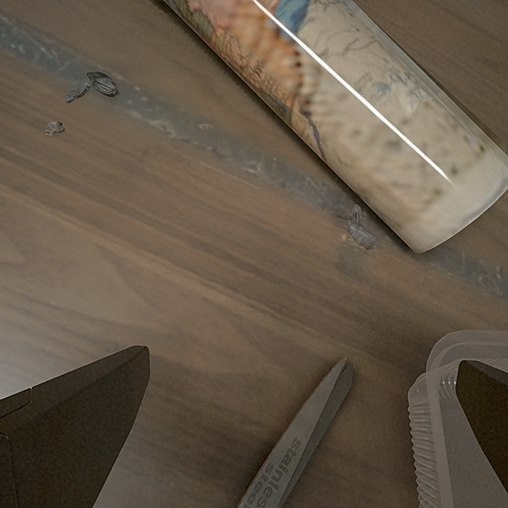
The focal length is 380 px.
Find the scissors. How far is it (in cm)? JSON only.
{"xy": [268, 494], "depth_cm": 15.4}
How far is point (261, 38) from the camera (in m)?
0.182
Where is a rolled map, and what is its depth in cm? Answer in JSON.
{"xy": [430, 168], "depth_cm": 17.0}
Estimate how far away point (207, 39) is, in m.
0.205
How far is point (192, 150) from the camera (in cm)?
20.6
